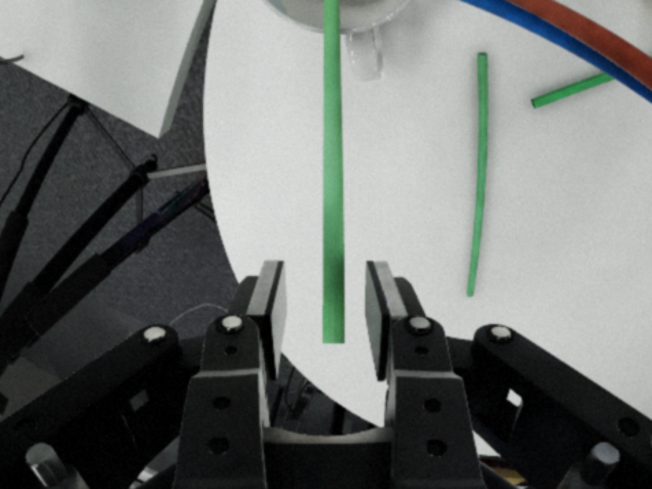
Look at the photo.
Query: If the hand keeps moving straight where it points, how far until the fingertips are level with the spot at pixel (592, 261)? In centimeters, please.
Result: ~18.8 centimeters
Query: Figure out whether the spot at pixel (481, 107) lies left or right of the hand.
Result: right
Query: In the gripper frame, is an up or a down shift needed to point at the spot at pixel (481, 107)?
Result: up
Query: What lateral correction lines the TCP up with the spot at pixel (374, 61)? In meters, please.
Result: right 0.027 meters
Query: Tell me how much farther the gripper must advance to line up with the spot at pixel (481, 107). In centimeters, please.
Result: ~16.2 centimeters
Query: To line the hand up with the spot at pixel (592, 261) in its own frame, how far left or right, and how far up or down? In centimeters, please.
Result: right 28.4 centimeters; down 7.9 centimeters
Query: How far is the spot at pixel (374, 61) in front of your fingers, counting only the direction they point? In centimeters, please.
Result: ~9.0 centimeters
